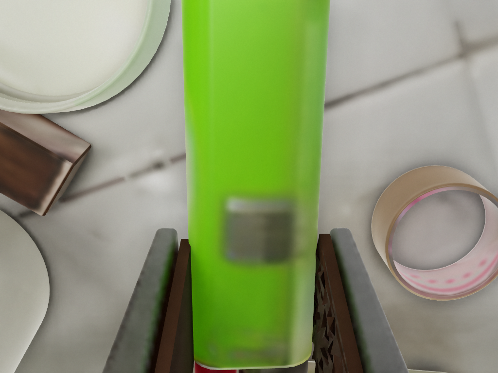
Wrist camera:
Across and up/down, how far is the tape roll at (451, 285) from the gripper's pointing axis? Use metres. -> Right by 0.051 metres, down by 0.020 metres.
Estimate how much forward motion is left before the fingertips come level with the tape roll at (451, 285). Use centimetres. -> 2.8 centimetres.
